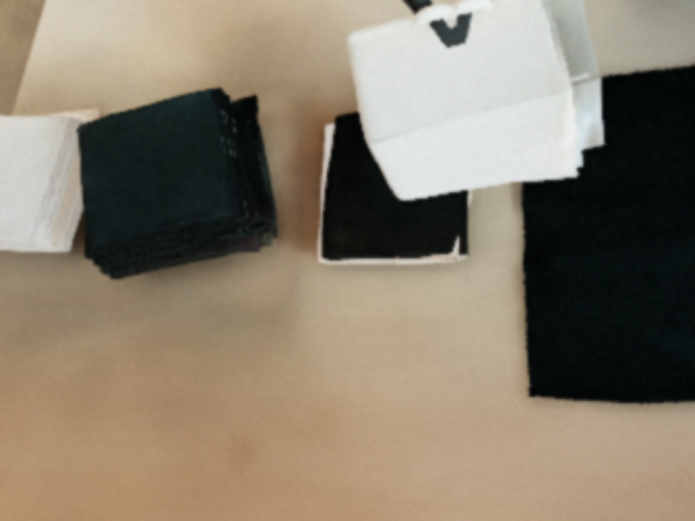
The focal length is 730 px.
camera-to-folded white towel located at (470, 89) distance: 52.9 centimeters.
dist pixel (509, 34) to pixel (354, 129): 23.4 centimeters.
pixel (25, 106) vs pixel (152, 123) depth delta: 17.5 centimeters.
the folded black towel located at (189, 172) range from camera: 68.1 centimeters.
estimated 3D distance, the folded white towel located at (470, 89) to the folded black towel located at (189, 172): 28.6 centimeters.
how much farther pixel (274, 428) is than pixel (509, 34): 13.0 centimeters.
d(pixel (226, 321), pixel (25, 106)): 41.8 centimeters.
